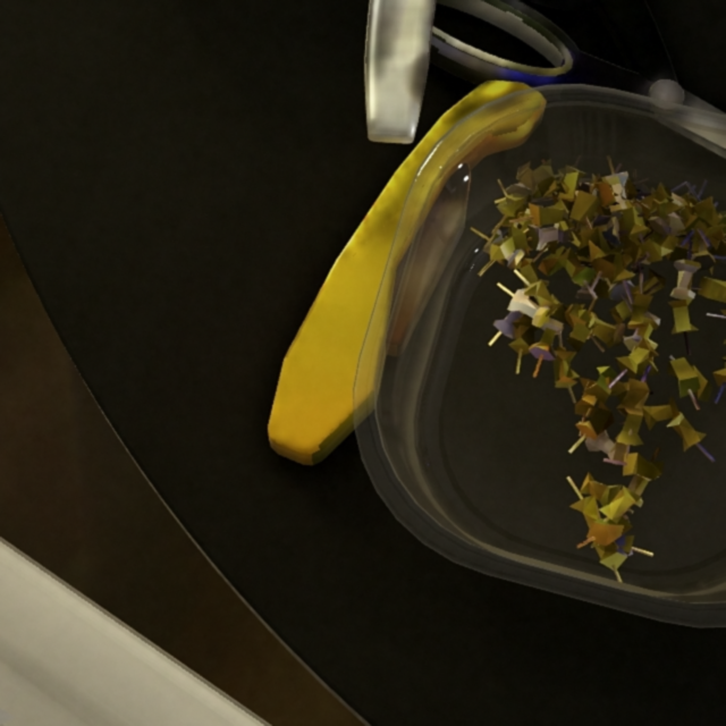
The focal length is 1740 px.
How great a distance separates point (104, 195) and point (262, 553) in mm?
147

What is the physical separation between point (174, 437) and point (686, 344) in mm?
181

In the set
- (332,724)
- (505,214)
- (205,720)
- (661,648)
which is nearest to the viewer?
(205,720)

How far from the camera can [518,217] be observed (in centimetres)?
61.6

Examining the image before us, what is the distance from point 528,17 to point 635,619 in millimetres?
223

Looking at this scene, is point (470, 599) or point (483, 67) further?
point (483, 67)

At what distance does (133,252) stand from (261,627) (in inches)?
28.80

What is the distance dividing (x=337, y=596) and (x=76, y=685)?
0.162m

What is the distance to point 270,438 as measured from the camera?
59.0 cm

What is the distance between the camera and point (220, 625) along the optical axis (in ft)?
4.336

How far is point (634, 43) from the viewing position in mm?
638

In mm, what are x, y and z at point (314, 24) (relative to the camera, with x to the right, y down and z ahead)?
(-18, -128, 659)

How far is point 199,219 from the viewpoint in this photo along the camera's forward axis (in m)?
0.633

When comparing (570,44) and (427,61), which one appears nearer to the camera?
(427,61)

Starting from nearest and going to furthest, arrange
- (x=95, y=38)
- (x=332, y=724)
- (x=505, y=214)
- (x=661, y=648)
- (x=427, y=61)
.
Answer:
(x=427, y=61)
(x=661, y=648)
(x=505, y=214)
(x=95, y=38)
(x=332, y=724)

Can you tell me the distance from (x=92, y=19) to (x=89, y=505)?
0.742 metres

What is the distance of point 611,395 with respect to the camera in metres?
0.600

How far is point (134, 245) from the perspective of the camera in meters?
0.631

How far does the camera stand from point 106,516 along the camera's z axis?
1.352 meters

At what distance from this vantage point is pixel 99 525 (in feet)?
4.427

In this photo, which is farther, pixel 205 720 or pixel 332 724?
pixel 332 724

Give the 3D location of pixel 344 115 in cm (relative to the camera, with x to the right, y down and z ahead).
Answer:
(-0.7, -9.2, 64.6)

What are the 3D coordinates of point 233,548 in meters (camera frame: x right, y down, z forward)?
(-0.044, 0.063, 0.593)
